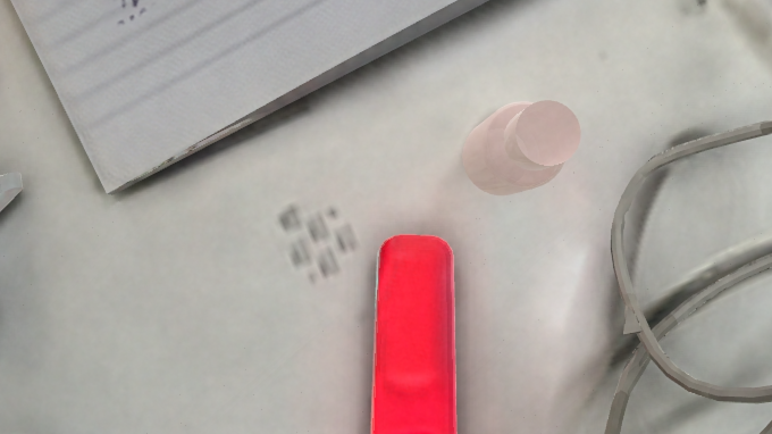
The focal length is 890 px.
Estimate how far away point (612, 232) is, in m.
0.241
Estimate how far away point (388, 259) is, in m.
0.224
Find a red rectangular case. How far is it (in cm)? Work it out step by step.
Location: (414, 314)
Edges: (373, 334), (454, 334)
Size in pixels = 454 − 373 = 81 px
Real size ≈ 2.1 cm
Depth = focal length × real size ÷ size in pixels = 890 × 2.1 ÷ 81 = 23.1 cm
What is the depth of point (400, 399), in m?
0.220
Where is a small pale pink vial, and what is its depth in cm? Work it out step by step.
Location: (527, 144)
Edges: (508, 104), (535, 187)
Size in pixels = √((535 − 508)² + (187 − 104)²) = 87 px
Real size ≈ 2.0 cm
Depth = focal length × real size ÷ size in pixels = 890 × 2.0 ÷ 87 = 20.5 cm
